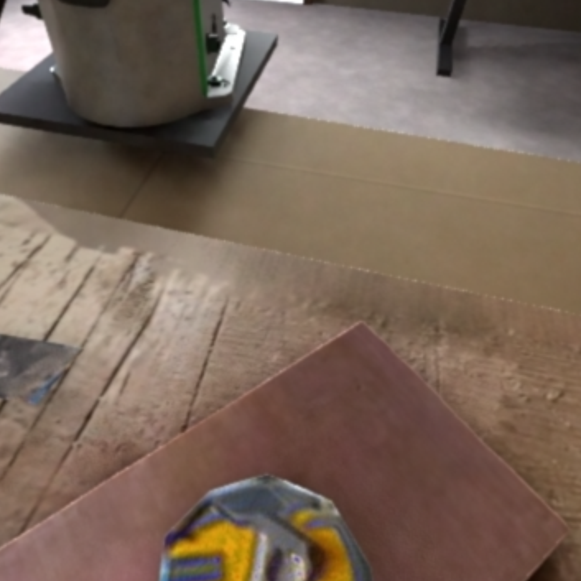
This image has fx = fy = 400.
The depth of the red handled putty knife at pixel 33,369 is 213 mm.
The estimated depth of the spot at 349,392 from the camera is 213 mm.
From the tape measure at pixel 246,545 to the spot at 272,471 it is 48 mm.
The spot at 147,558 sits 160 mm from the camera.
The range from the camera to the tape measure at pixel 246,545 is 139 mm.
